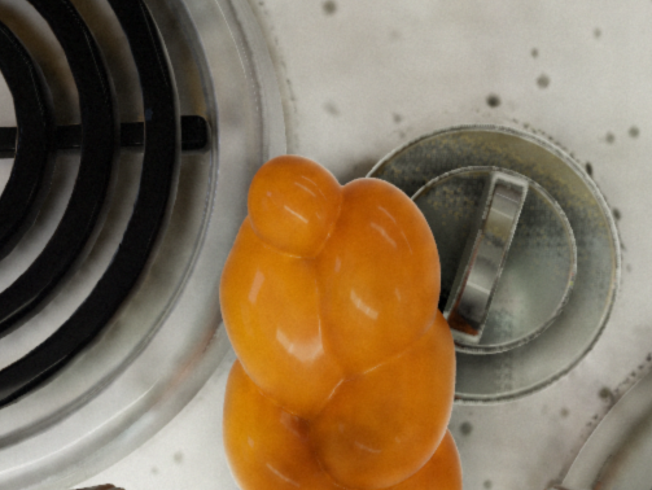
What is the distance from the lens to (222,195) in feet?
0.567

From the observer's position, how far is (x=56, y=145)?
0.568 feet

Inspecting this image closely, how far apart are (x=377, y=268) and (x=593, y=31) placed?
73mm

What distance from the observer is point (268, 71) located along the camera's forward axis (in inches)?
7.19

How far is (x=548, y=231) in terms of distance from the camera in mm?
170

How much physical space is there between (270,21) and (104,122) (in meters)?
0.041

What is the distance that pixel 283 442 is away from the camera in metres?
0.154

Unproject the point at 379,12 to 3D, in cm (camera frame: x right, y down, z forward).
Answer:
(1.0, -4.5, 18.8)

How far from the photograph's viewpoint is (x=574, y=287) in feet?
0.574

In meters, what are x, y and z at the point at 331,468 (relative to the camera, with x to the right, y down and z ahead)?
(0.001, 0.035, 0.151)

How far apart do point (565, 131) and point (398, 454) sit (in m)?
0.074

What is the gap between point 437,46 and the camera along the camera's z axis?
0.187 meters

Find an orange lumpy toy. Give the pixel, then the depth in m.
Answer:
(309, 414), 0.155 m

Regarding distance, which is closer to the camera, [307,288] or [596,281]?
[307,288]

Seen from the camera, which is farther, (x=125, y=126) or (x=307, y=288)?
(x=125, y=126)

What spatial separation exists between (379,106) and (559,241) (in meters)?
0.044

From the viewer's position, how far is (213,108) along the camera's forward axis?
17.7cm
